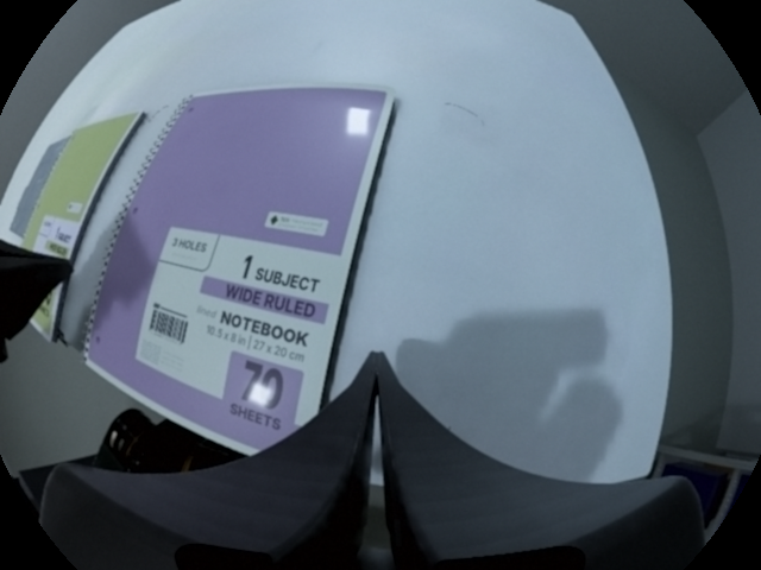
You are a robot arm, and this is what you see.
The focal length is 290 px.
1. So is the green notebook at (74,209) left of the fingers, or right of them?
left
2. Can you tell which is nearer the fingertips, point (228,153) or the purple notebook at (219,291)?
the purple notebook at (219,291)
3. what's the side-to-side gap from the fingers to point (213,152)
left 0.123 meters
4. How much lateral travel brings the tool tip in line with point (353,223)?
left 0.013 meters
